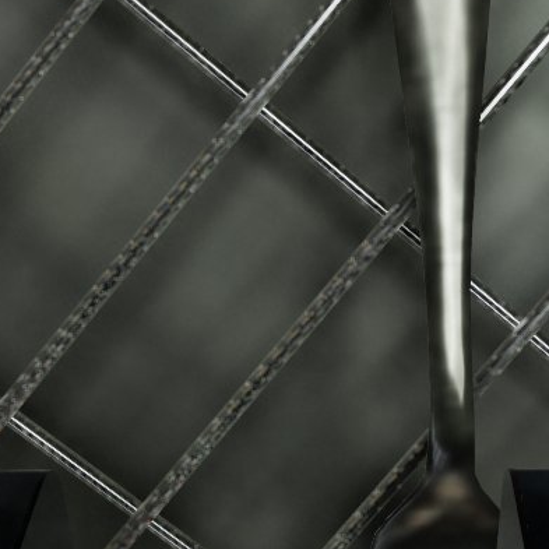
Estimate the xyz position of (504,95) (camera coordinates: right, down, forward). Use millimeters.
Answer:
(34, -26, 159)

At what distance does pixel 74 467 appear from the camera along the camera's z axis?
0.563 feet

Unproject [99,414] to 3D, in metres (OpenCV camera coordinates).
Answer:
(-0.031, 0.025, 0.195)

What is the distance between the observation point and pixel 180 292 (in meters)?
0.189

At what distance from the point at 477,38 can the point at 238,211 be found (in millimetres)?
55

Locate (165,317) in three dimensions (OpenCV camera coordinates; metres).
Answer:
(-0.019, 0.008, 0.191)

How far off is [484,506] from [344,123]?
0.067 m

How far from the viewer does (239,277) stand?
0.619 ft

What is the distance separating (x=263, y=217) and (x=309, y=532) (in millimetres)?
60

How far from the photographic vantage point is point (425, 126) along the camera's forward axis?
0.149 metres

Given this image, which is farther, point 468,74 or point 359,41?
point 359,41

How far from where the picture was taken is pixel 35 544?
0.275 ft

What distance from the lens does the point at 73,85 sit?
0.596ft

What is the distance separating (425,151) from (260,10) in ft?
0.148

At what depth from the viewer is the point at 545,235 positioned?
186mm

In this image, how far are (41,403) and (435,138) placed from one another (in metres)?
0.088

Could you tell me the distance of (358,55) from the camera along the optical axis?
18.0 centimetres

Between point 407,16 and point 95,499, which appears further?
point 95,499

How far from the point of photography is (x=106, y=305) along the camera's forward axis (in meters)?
0.190
